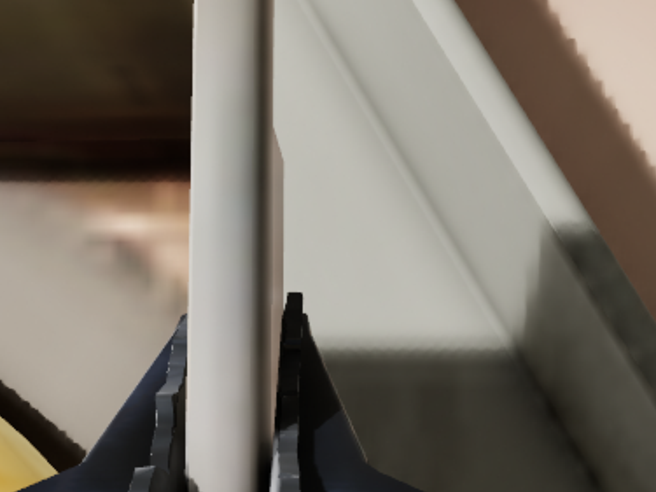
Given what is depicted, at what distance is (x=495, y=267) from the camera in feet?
0.779

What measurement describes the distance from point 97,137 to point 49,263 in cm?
1.4

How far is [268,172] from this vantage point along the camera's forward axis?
11.0 centimetres

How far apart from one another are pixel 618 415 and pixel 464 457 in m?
0.042

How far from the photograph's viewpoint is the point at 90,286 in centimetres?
16.7

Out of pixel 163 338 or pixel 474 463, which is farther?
pixel 474 463

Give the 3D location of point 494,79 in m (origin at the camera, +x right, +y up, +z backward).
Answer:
(0.021, 0.021, -0.201)

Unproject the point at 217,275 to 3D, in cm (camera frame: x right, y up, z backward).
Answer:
(-0.7, -0.2, -10.6)

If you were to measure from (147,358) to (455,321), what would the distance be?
0.098 meters

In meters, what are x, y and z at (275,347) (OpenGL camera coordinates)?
(-0.005, -0.010, -0.155)

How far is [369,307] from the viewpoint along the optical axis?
0.257 m

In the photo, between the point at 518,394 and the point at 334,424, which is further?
the point at 518,394

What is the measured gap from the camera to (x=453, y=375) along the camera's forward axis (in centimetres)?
25.3

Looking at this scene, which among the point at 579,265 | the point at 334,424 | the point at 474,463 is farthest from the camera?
the point at 474,463

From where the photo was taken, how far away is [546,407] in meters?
0.250

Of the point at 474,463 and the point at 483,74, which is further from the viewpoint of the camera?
the point at 474,463

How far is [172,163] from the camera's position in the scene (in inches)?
6.65

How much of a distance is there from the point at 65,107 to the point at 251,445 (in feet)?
0.208

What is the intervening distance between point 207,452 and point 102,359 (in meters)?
0.063

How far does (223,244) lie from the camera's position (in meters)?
0.107

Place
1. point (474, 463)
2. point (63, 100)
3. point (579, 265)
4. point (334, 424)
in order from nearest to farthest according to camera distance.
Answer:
point (334, 424), point (63, 100), point (579, 265), point (474, 463)

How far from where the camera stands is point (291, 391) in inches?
4.50

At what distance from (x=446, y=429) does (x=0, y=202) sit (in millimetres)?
103
